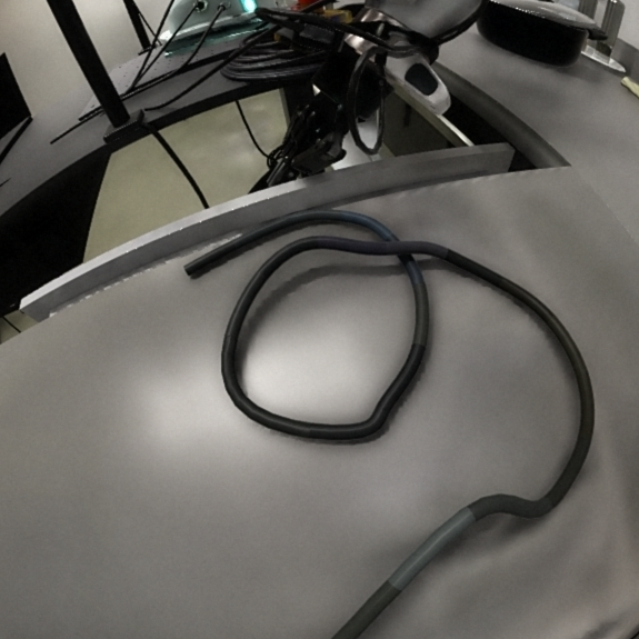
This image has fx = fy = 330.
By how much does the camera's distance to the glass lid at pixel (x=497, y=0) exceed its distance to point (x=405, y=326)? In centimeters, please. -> 16.9
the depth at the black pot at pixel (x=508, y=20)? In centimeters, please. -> 35.9
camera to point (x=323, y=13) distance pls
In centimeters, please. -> 28.6
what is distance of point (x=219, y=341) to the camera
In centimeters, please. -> 20.2
